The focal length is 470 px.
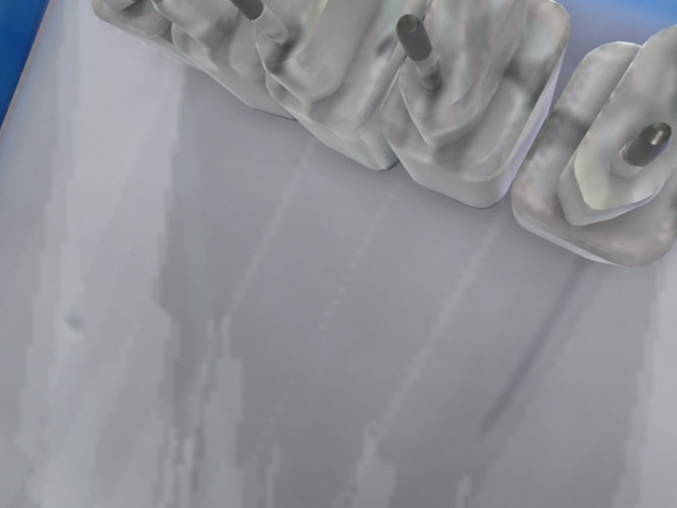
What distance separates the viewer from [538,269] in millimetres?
134

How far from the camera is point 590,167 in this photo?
72mm

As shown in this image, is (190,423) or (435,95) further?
(190,423)

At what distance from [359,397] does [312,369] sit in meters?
0.02

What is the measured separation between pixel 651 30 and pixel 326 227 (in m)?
0.10

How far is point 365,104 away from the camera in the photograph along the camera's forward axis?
107mm

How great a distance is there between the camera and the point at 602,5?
5.00 inches

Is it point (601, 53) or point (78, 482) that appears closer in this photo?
point (601, 53)

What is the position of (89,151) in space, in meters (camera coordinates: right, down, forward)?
(-0.103, -0.042, 0.192)

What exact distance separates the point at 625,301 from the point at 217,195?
0.14 meters

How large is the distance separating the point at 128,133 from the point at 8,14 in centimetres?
7.4

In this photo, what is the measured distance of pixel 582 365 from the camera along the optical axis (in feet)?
0.42

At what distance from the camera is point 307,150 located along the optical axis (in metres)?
0.16

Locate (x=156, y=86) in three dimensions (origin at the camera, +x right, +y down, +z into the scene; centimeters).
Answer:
(-7.1, -6.5, 18.2)

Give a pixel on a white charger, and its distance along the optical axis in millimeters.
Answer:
[454, 122], 88 millimeters

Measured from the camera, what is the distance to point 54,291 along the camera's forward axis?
19.6 centimetres

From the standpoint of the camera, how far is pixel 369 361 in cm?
15.0

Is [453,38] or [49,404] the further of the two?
[49,404]
